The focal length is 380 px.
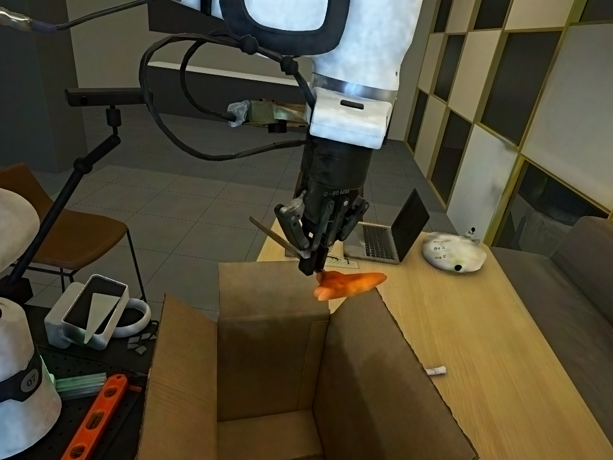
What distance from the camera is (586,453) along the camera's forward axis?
0.803m

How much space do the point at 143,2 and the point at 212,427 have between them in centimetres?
48.0

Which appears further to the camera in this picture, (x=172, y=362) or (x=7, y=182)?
(x=7, y=182)

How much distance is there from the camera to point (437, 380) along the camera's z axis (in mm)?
931

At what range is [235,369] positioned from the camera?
27.63 inches

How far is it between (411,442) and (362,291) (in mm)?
185

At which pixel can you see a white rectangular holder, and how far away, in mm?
(81, 308), 826 mm

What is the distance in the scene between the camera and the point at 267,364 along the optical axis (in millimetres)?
717

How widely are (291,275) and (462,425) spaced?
1.699ft

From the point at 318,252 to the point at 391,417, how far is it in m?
0.235

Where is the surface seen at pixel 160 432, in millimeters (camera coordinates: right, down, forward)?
(-155, 215, 405)

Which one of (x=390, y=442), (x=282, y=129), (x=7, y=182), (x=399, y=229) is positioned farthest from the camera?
(x=7, y=182)

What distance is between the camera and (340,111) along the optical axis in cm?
32.4

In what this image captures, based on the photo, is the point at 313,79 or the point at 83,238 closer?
the point at 313,79

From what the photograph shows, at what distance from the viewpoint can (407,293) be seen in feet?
4.070

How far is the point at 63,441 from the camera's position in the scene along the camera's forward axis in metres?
0.657

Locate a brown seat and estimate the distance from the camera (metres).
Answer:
(73, 250), 1.676 metres

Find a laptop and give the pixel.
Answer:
(412, 220)

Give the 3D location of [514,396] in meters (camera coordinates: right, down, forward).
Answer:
(0.500, 0.401, 0.915)

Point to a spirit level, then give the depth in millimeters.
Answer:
(117,385), 737 millimeters

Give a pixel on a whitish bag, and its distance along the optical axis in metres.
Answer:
(465, 259), 1.394 metres

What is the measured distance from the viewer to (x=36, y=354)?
0.605m
